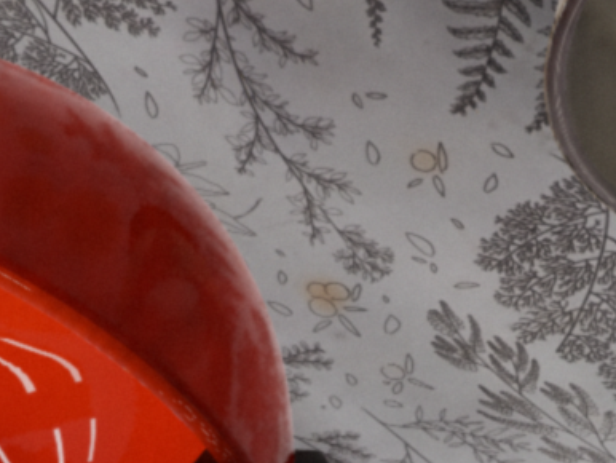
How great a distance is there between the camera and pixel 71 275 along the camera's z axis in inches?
4.07

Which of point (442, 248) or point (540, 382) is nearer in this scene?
point (442, 248)

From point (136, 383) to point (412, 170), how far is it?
0.462 ft

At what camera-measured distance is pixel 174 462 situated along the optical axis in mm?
175

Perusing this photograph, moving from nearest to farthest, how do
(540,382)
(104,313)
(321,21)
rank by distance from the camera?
(104,313) < (321,21) < (540,382)

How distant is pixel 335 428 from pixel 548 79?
246 mm

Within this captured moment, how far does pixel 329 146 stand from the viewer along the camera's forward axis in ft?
0.990

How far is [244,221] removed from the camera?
12.96 inches

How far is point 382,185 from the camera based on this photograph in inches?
12.15

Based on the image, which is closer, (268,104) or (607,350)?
(268,104)

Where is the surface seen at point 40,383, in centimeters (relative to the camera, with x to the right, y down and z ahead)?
(-4.6, 2.6, 18.8)

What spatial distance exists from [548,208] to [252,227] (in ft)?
0.287

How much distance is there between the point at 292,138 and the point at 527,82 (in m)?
0.066

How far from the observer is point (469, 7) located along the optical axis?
0.263 m

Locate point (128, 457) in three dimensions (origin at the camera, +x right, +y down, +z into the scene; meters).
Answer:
(-0.030, 0.038, 0.182)

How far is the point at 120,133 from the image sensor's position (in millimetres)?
129

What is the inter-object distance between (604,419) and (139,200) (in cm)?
27.8

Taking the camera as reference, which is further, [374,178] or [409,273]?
[409,273]

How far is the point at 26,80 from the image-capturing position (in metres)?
0.126

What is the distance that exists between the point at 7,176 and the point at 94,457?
89 mm

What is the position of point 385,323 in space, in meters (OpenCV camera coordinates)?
(0.025, 0.029, 0.350)

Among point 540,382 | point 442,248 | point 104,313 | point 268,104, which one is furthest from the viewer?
point 540,382

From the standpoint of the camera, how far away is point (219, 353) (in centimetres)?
11.6
